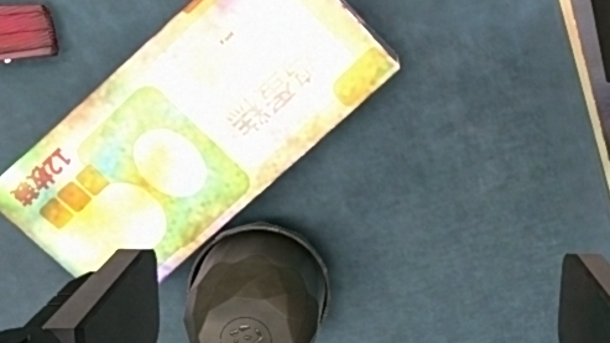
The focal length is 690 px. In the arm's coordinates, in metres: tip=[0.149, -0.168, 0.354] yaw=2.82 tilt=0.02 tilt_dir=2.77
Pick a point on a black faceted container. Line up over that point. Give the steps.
Black faceted container: at (229, 318)
Going straight down, the gripper lands at: (356, 98)
Gap right in the picture: about -0.063 m
Gap up in the picture: about -0.101 m
Picture right, in the arm's axes = (cos(yaw), sin(yaw)) = (cos(2.82), sin(2.82)) = (-0.949, 0.316)
Picture up, in the arm's axes = (-sin(yaw), cos(yaw)) = (-0.316, -0.949)
Move = gap right * picture right + gap up * picture up = -0.063 * (-0.949, 0.316) + (-0.101) * (-0.316, -0.949) = (0.092, 0.076) m
Goal = tip + move = (0.149, -0.168) + (0.092, 0.076) = (0.241, -0.092) m
Length of the move = sqrt(0.092^2 + 0.076^2) = 0.119 m
Lined up already (within 0.02 m)? 0.119 >= 0.02, so no
